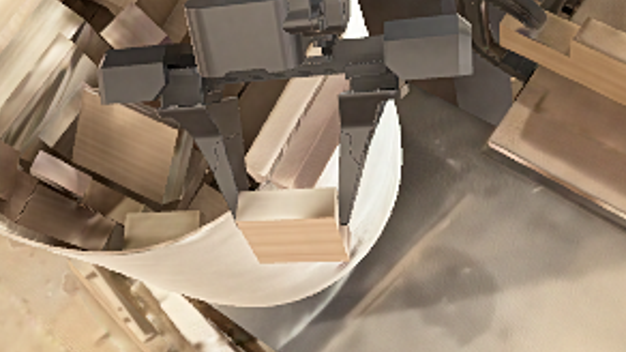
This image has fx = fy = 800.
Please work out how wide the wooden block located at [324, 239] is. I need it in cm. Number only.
5.3
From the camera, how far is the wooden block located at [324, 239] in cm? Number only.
42.6
